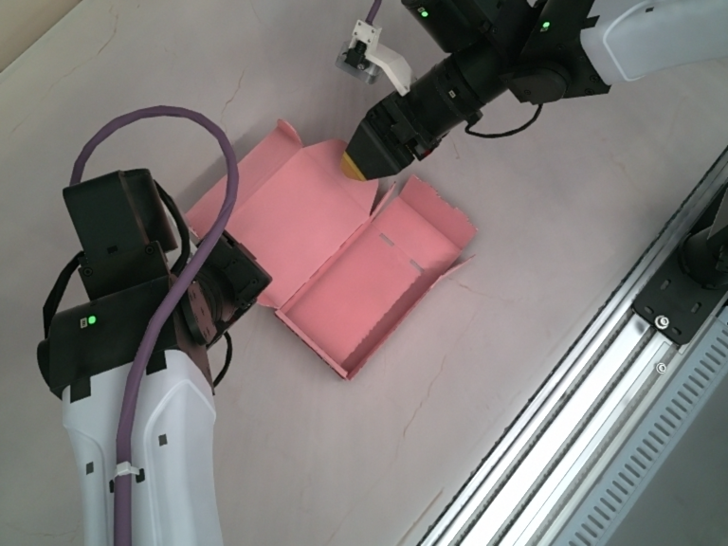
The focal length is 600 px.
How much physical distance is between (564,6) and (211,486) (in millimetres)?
413

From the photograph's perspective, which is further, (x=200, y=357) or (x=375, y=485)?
(x=375, y=485)

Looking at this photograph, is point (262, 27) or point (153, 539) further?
point (262, 27)

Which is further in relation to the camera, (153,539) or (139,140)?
(139,140)

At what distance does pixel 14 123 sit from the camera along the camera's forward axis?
2.323 feet

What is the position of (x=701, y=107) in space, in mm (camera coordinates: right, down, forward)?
(410, -201, 724)

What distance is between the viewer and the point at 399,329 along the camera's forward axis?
65.8 centimetres

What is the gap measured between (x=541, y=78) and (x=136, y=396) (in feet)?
1.191

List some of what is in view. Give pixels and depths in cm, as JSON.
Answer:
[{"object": "pink box", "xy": [303, 191], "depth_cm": 63.1}]

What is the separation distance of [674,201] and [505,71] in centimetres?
33.7

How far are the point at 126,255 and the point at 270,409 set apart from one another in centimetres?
31.7

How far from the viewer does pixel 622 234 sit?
686 millimetres

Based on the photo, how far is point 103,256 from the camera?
36.3cm

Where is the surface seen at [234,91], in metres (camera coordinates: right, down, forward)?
(-0.157, -0.220, 0.721)

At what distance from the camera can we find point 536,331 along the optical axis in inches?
25.96

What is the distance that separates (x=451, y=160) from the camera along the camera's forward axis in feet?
2.310

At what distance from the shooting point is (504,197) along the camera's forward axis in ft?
2.278

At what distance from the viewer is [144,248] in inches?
14.40
